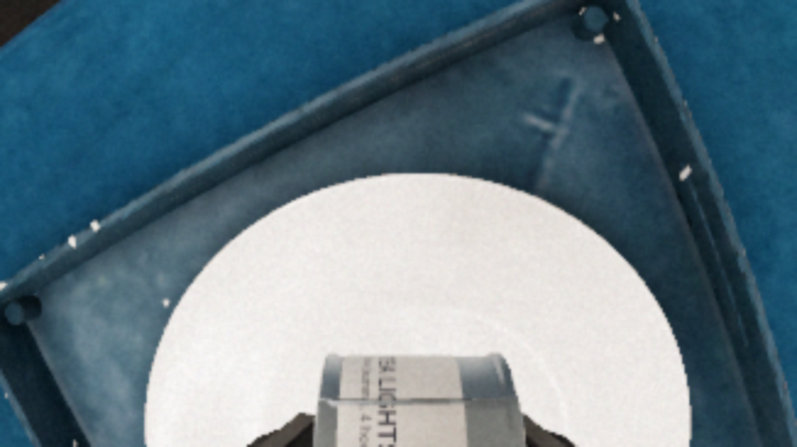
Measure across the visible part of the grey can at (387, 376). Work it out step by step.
True size ≈ 3.7 cm
Edge pixels: (320, 376), (513, 376)
Size in the image = 513 − 320 = 193 px
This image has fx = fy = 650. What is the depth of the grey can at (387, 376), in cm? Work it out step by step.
Distance from the camera = focal length × true size ÷ size in the image = 650 × 3.7 ÷ 193 = 12.5 cm
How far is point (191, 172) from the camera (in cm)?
20.7
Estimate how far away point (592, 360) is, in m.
0.23
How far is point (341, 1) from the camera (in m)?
0.23
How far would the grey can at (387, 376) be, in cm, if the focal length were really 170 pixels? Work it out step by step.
Distance from the camera = focal length × true size ÷ size in the image = 170 × 3.7 ÷ 193 = 3.3 cm
